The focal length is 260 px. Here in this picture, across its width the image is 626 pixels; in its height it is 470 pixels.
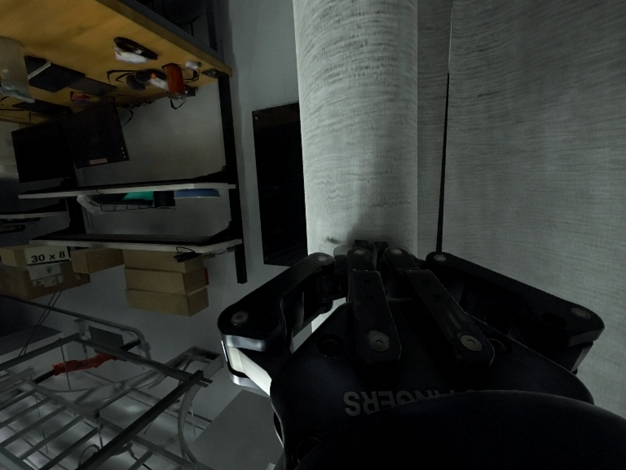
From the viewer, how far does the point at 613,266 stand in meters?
0.161

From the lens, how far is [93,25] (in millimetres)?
1019

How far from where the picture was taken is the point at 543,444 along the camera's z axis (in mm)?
33

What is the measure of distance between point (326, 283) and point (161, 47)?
154.1cm

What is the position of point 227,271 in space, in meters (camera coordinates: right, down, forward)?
(-0.600, 0.253, 1.823)

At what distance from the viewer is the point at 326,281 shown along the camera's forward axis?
4.72 inches

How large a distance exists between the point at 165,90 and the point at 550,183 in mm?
2027

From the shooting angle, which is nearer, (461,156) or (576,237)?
(576,237)

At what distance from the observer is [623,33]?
5.68 inches

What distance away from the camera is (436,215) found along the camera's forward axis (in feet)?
0.738

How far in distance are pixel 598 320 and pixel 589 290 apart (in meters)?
0.127

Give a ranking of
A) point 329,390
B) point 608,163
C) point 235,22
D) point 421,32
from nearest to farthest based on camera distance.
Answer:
point 329,390
point 608,163
point 421,32
point 235,22

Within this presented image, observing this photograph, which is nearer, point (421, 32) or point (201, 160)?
point (421, 32)

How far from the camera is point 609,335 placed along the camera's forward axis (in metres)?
0.167

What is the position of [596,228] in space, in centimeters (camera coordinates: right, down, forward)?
(17.9, -0.4, 16.5)

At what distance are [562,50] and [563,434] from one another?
9.29 inches

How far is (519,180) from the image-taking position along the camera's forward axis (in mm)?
202

